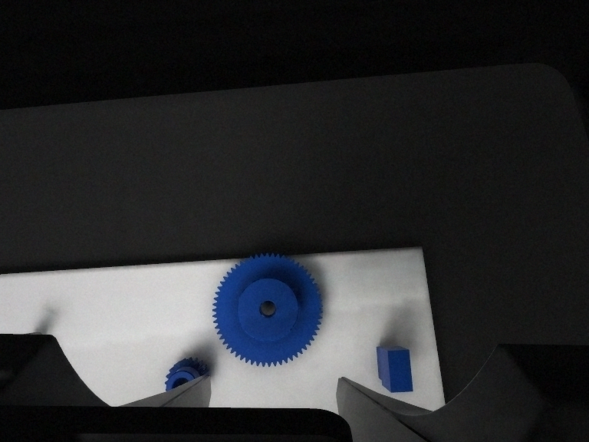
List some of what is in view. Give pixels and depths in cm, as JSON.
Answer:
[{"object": "small blue block", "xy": [394, 367], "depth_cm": 18.2}]

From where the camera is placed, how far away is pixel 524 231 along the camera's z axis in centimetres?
23.6

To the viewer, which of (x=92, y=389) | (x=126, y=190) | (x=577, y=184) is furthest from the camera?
(x=577, y=184)

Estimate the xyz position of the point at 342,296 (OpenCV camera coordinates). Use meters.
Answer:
(0.029, 0.046, 0.213)

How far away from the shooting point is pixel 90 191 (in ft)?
0.73

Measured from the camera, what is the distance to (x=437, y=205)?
0.24 m

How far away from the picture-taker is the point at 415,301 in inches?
8.47

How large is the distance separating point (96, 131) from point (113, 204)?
52mm

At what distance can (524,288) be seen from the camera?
22.8 cm

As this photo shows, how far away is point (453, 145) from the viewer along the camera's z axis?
0.807ft

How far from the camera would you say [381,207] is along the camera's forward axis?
23.3 cm

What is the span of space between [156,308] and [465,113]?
245mm

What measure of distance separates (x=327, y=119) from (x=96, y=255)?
0.17m

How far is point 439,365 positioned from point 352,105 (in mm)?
180

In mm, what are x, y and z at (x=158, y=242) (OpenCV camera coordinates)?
(-85, 14, 219)

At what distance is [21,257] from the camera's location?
21.3cm

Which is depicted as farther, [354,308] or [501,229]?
[501,229]

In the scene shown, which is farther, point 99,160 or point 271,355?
point 99,160
